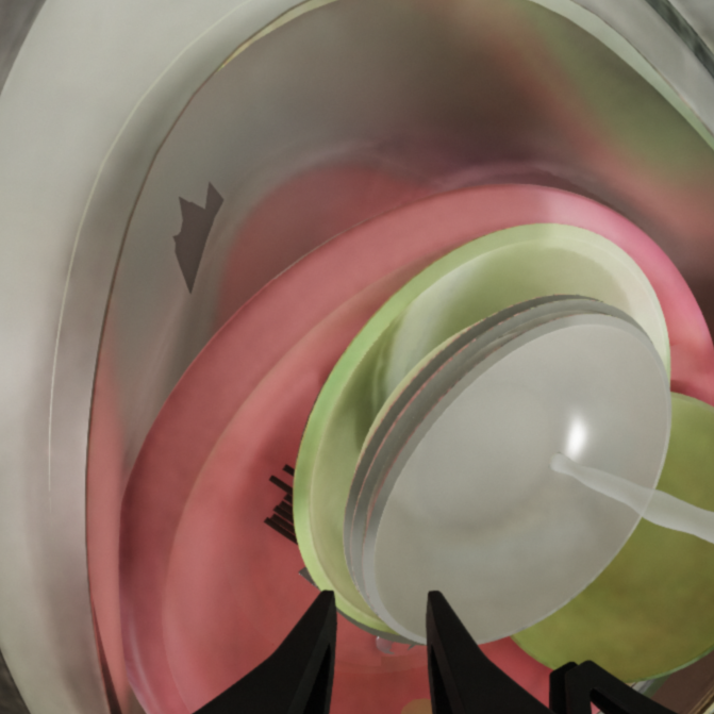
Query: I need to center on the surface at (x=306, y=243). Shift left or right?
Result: left
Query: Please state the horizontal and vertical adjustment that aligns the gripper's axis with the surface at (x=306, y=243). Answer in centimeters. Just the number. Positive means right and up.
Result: [-4.3, 9.1]
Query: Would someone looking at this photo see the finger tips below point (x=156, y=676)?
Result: no
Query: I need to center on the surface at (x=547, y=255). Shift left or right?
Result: right
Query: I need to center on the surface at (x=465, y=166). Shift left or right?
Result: right
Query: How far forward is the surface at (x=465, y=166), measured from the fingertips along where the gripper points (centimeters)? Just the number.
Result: 13.0
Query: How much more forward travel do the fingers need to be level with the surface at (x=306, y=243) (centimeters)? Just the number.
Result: 15.0
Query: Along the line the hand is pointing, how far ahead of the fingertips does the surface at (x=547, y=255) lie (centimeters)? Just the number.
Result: 9.5
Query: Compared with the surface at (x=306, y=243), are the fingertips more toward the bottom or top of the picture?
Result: bottom
